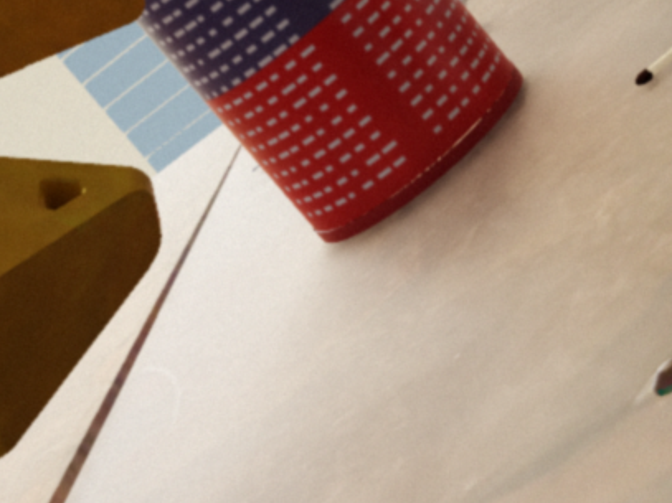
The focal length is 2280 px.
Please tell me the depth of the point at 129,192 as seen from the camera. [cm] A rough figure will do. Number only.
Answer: 30
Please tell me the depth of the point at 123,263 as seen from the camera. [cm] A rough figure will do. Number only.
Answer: 30
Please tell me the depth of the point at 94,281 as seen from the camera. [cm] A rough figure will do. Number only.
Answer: 30
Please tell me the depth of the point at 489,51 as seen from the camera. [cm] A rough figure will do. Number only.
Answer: 55
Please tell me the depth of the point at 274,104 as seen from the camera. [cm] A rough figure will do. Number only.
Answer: 54
